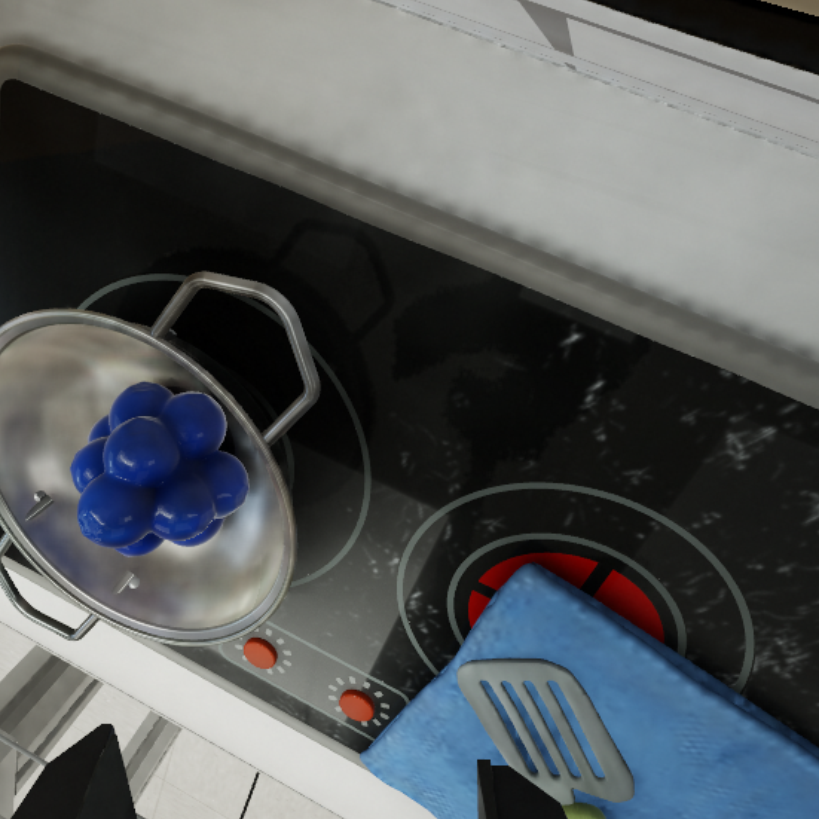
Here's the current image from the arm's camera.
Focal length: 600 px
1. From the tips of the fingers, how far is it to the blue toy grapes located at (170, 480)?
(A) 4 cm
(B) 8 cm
B
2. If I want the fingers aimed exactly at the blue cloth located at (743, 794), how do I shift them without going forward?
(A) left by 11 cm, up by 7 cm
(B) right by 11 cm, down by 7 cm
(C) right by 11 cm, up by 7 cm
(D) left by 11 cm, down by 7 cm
B
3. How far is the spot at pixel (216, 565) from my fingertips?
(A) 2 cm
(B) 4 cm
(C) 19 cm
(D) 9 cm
D
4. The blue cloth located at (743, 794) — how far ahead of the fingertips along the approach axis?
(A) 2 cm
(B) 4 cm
B
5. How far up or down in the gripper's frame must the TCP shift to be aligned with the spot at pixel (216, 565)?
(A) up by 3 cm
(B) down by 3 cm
B
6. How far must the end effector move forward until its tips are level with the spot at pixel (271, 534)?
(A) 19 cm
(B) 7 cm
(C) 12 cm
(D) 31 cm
B
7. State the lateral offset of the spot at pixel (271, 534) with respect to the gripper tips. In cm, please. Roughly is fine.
left by 2 cm
